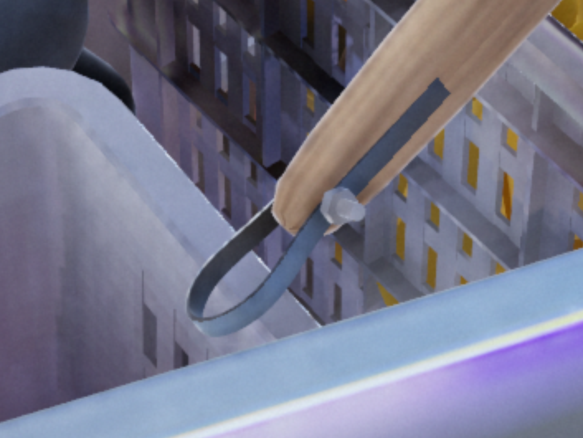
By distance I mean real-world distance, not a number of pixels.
Q: how far is it the point at (9, 313) to the point at (407, 237)
Round it. Reply in plain English.
A: The point at (9, 313) and the point at (407, 237) are 18 cm apart.
Q: Depth to the point at (293, 263), please. Round it. Reply in plain English.
A: From the look of it, the point at (293, 263) is 47 cm from the camera.
Q: What's the range from the camera to the point at (9, 313)? Round it. Reply in plain English.
A: From where the picture was taken, the point at (9, 313) is about 92 cm away.
Q: How much farther from the camera is the point at (577, 33) than the point at (408, 101)? Round it. Reply in plain English.
A: The point at (577, 33) is more remote from the camera than the point at (408, 101) by 46 cm.
Q: Estimate the camera's range to the point at (407, 237). Round it. Reply in plain English.
A: The z-distance from the camera to the point at (407, 237) is 104 cm.
Q: Depth estimate for the point at (266, 61), please. Round it. Reply in plain English.
A: The distance from the camera to the point at (266, 61) comes out to 105 cm.
Q: depth of the point at (189, 166)
Round it. Reply in plain English.
A: From the lens, the point at (189, 166) is about 117 cm away.
